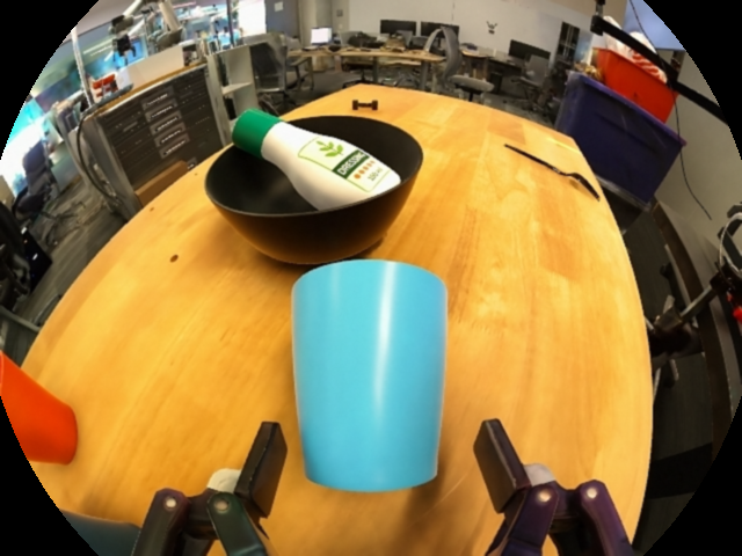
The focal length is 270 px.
lateral correction for the spot at pixel x=319, y=238: left 35 mm
sideways alignment to the spot at pixel x=533, y=253: right 144 mm
lateral gap from the gripper to the spot at pixel x=171, y=246: left 205 mm
